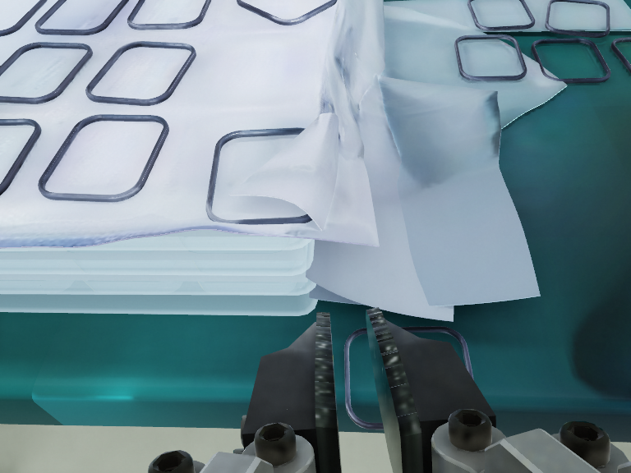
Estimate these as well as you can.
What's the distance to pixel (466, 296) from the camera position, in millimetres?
172 millimetres
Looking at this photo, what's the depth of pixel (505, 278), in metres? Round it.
0.17 metres
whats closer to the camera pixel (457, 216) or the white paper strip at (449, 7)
Pixel (457, 216)
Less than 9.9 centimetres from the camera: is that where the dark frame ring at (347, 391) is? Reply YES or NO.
NO
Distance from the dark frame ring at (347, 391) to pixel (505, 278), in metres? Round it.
0.07 metres
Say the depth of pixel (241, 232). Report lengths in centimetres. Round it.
14 centimetres
